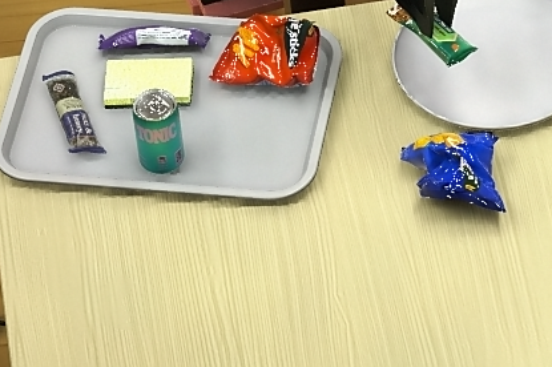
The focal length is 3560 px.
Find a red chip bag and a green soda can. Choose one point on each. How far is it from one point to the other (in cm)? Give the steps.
Red chip bag: pixel (254, 48), depth ≈ 456.6 cm
Green soda can: pixel (152, 153), depth ≈ 444.1 cm
Offset across the image ≈ 17.4 cm
Depth offset = 456.6 − 444.1 = 12.5 cm
Straight-line distance = √(offset across the image² + depth offset²) = √(17.4² + 12.5²) = 21.4 cm
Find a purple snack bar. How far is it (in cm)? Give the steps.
Location: (156, 35)
Opposite edges: (100, 37), (209, 37)
Size in pixels = 209 − 100 = 109 px
True size ≈ 14.5 cm
Depth = focal length × true size ÷ size in pixels = 3560 × 14.5 ÷ 109 = 473.6 cm
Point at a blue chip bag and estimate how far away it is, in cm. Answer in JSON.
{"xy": [472, 169], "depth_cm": 442.1}
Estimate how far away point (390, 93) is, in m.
4.57
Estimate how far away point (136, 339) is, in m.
4.29
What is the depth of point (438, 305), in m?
4.32
